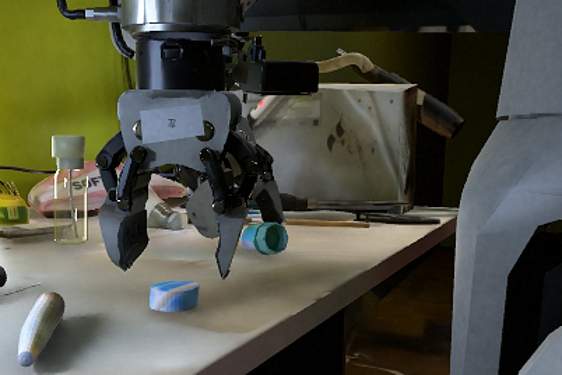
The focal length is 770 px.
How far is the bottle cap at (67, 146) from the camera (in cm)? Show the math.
Physical size ≈ 3.0 cm
Edges: (52, 146), (85, 146)
Size in the image = 85 - 52 = 33 px
Depth = focal length · physical size / size in the image = 770 · 3.0 / 33 = 70.0 cm
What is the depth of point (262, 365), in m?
1.139
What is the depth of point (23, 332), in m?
0.404
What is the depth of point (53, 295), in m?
0.463
